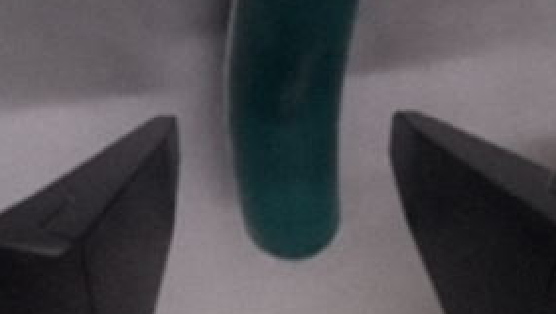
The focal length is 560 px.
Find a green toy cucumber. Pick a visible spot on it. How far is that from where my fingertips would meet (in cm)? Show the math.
Where the fingertips would meet: at (284, 138), depth ≈ 11.2 cm
Green toy cucumber: at (292, 113), depth ≈ 10.2 cm
Forward = object depth − fingertip depth = 10.2 − 11.2 = -1.0 cm
Right of the fingertips ≈ 0.1 cm
Down from the fingertips ≈ -0.5 cm
Straight-line distance = √(forward² + right² + down²) = √((-1.0)² + 0.1² + (-0.5)²) = 1.1 cm
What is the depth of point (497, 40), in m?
0.129
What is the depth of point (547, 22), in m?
0.128
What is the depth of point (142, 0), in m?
0.116
